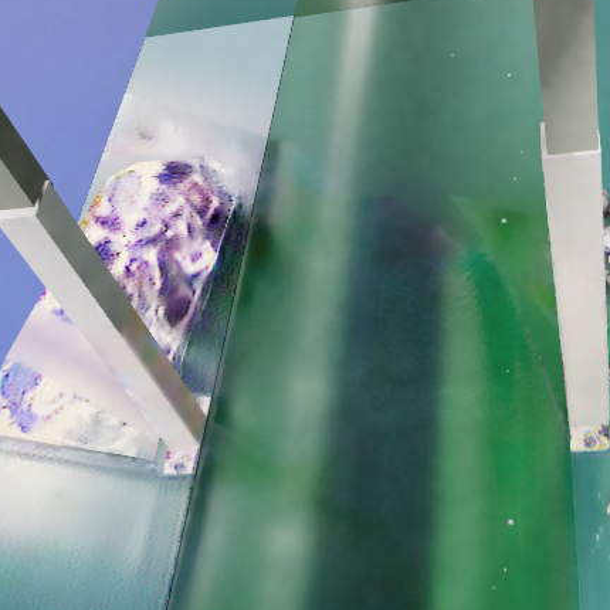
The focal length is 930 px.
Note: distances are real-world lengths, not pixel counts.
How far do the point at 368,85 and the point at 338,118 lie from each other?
8.5 cm

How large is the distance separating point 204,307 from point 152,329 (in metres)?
0.09

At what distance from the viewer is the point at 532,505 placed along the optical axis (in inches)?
39.24

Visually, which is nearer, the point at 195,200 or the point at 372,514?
the point at 372,514

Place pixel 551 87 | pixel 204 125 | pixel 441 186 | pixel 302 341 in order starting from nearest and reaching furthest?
1. pixel 551 87
2. pixel 302 341
3. pixel 441 186
4. pixel 204 125

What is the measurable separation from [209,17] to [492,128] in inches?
26.35

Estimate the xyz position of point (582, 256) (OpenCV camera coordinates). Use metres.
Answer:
(0.247, -0.044, 0.812)

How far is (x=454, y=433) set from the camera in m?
1.08

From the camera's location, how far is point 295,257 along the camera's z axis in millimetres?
1327

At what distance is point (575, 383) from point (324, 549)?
33.3 cm

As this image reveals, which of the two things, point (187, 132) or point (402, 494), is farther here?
point (187, 132)

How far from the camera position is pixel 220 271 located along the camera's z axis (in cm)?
134.5

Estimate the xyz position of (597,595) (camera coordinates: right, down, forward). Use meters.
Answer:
(0.296, 0.294, 0.918)

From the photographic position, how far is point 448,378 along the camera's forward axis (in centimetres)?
112.9

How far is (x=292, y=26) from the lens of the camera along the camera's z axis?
1.69 metres

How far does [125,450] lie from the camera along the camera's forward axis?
1176 millimetres

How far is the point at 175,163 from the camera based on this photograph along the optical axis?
150.2cm

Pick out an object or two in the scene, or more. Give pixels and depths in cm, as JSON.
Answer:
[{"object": "white upright post", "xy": [578, 264], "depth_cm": 82.2}]
